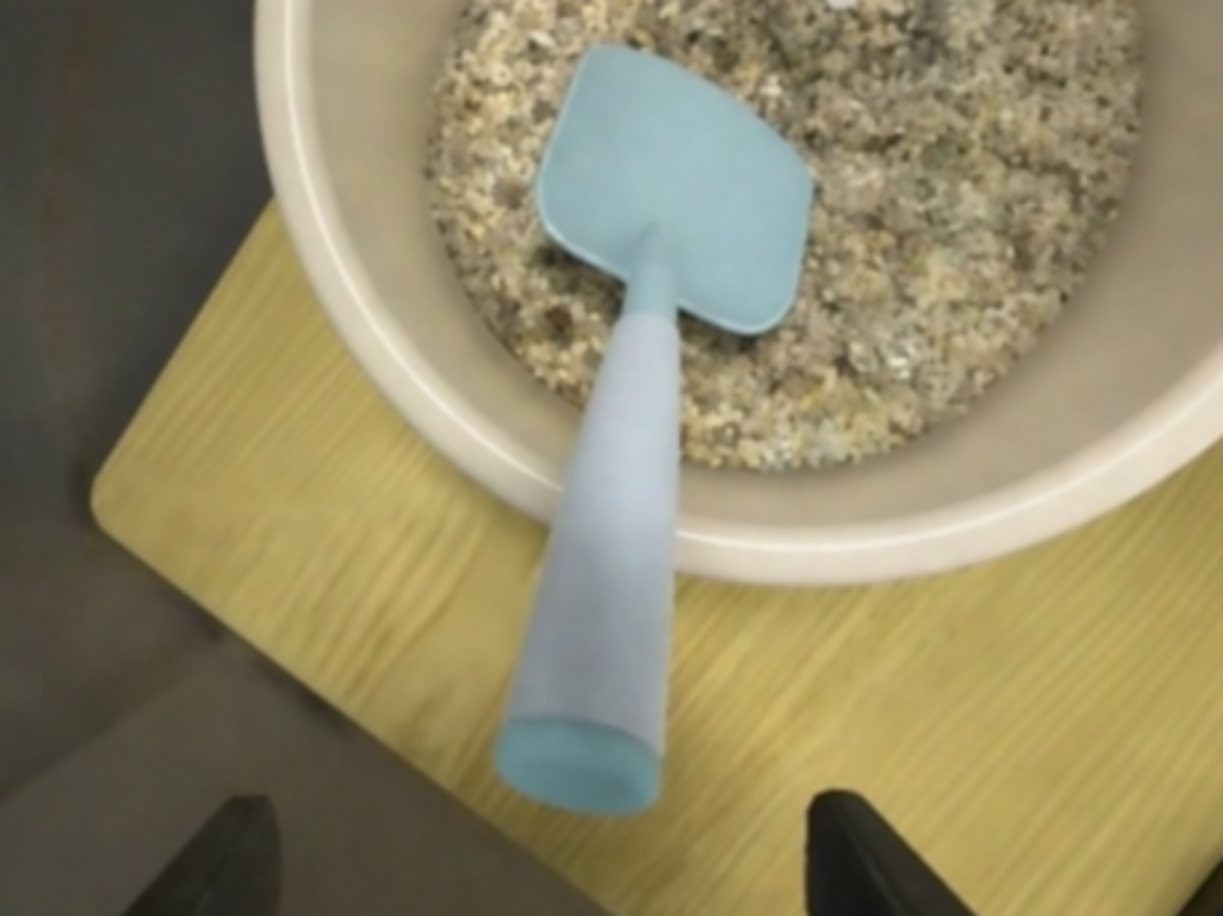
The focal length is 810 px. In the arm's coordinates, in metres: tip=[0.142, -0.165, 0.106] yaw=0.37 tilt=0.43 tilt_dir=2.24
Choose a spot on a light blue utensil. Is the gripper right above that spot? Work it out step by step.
Light blue utensil: pixel (627, 149)
Spot straight below the gripper: (555, 757)
Error right in the image ≈ 0.008 m
Error up in the image ≈ 0.110 m
Image right, in the arm's axes = (cos(yaw), sin(yaw)) = (cos(0.37), sin(0.37)) = (0.932, 0.362)
Image up, in the arm's axes = (-sin(yaw), cos(yaw)) = (-0.362, 0.932)
Move = error right × image right + error up × image up = 0.008 × (0.932, 0.362) + 0.110 × (-0.362, 0.932) = (-0.032, 0.105) m
Target = tip + move = (0.142, -0.165) + (-0.032, 0.105) = (0.110, -0.060) m
Distance to move = √((-0.032)² + 0.105²) = 0.110 m
Lined up (within 0.02 m)? 0.110 ≥ 0.02, so no
